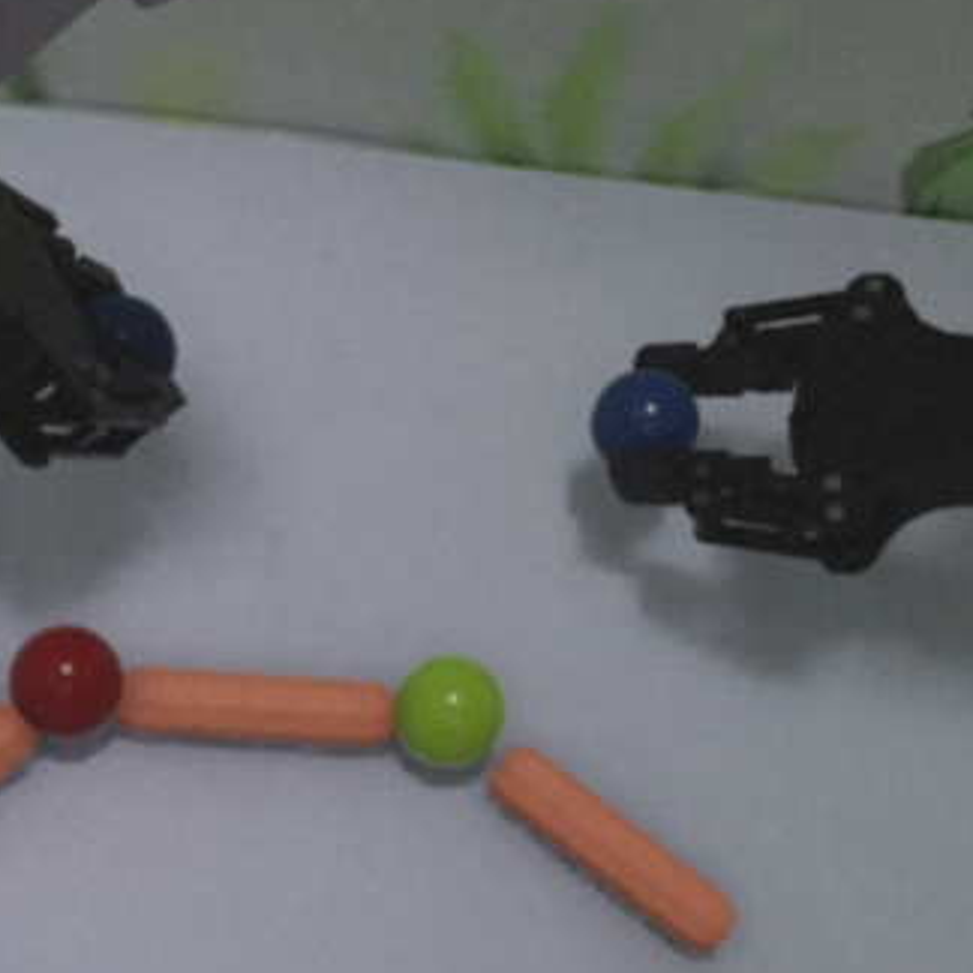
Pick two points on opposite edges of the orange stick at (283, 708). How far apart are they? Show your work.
True size ≈ 8.1 cm
Edge pixels: (123, 698), (393, 715)
Apparent size = √((393 - 123)² + (715 - 698)²) = 271 px
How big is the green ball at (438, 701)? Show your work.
True size ≈ 3.3 cm
Edge pixels: (408, 671), (487, 750)
Apparent size = √((487 - 408)² + (750 - 671)²) = 112 px
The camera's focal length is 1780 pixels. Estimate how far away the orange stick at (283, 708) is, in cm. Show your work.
Depth = focal length · true size / apparent size = 1780 · 8.1 / 271 = 53.2 cm
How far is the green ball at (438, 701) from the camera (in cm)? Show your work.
Depth = focal length · true size / apparent size = 1780 · 3.3 / 112 = 52.4 cm
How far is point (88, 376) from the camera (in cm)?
44.6
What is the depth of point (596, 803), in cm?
53.6
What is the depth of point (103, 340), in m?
0.512
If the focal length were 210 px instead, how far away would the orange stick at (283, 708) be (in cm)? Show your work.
Depth = focal length · true size / apparent size = 210 · 8.1 / 271 = 6.3 cm
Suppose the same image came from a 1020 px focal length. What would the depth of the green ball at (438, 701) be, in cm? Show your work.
Depth = focal length · true size / apparent size = 1020 · 3.3 / 112 = 30.1 cm
